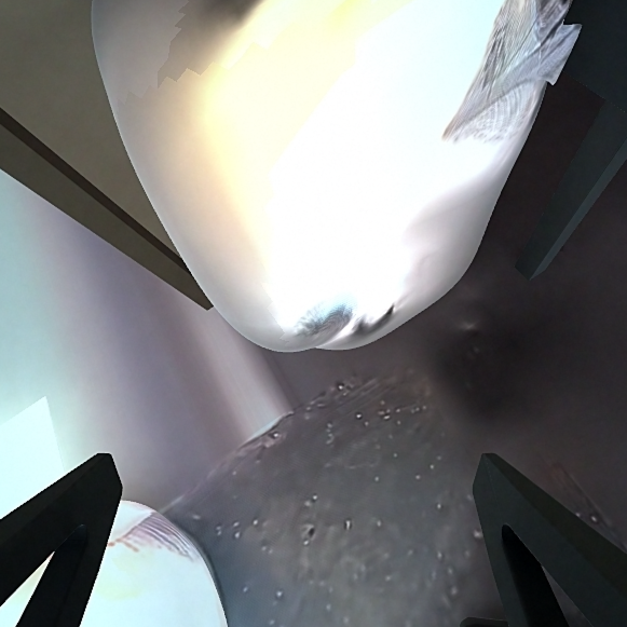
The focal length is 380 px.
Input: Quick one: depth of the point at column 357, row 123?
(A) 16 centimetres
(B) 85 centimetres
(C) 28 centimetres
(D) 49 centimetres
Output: C
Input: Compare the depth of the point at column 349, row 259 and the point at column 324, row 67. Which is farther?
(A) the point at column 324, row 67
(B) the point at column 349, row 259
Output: B
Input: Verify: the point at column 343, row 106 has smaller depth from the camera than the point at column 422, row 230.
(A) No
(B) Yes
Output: B
